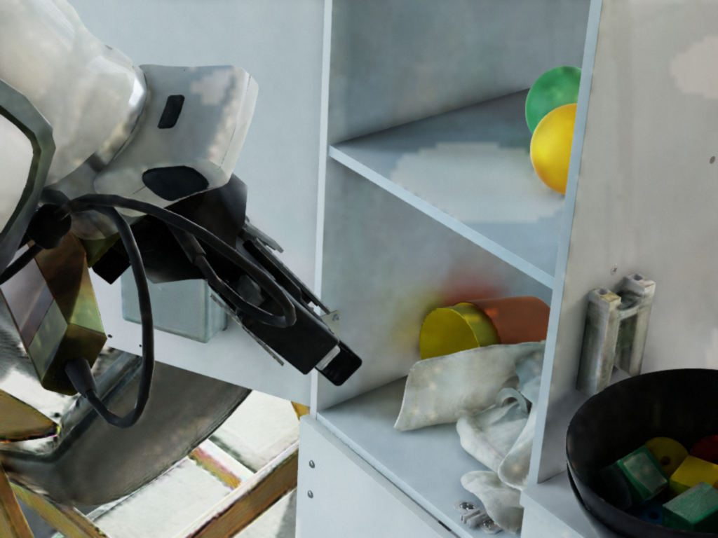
Query: Depth ordering question: the green block @ x=618, y=480 in front of the spot at pixel x=191, y=300 relative to the camera?
Result: Yes
Query: Work out how far the green block @ x=618, y=480 is from the spot at pixel x=563, y=443. Answer in a sentence.
Result: The green block @ x=618, y=480 and the spot at pixel x=563, y=443 are 65 millimeters apart.
Query: What is the distance between the camera and the spot at pixel x=167, y=7? Answer in a sentence.
Result: The range from the camera to the spot at pixel x=167, y=7 is 1086 millimeters.
Query: In this picture, how far from the camera is the spot at pixel x=563, y=443? Answer in a sentence.
Result: In camera coordinates, the spot at pixel x=563, y=443 has a depth of 983 millimeters.
